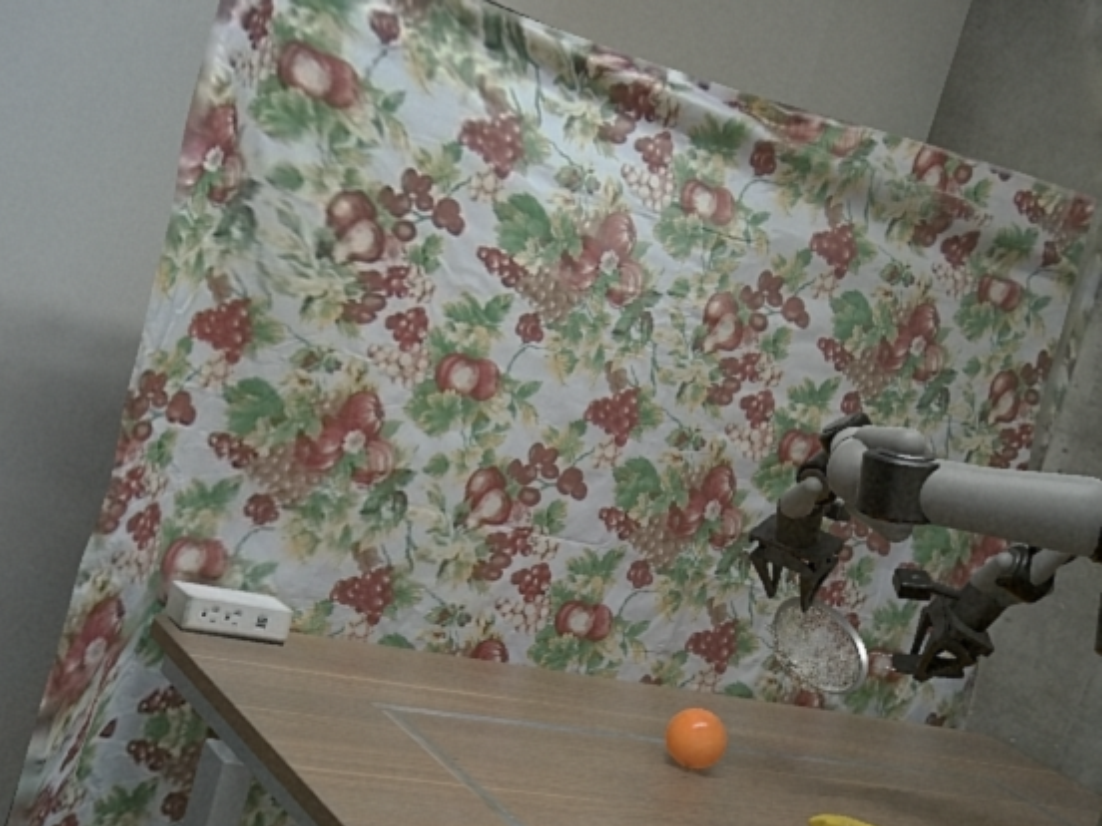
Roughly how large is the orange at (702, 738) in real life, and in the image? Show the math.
Physical span ≈ 7.6 cm
Opposite edges: (665, 738), (726, 738)
Span in the image = 726 − 665 = 61 px
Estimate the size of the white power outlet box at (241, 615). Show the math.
Physical span ≈ 15.7 cm
Opposite edges: (167, 604), (291, 623)
Span in the image = √((291 − 167)² + (623 − 604)²) = 125 px
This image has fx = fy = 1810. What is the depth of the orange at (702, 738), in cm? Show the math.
Depth = focal length × physical span / span in the image = 1810 × 7.6 / 61 = 225.5 cm
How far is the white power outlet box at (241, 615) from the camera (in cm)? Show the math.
Depth = focal length × physical span / span in the image = 1810 × 15.7 / 125 = 227.3 cm
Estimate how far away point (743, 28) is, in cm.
321.8
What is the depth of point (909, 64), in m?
3.384
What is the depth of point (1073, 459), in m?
2.981
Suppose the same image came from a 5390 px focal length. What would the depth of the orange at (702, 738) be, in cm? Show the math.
Depth = focal length × physical span / span in the image = 5390 × 7.6 / 61 = 671.5 cm
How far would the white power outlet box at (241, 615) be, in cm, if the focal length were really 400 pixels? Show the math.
Depth = focal length × physical span / span in the image = 400 × 15.7 / 125 = 50.2 cm
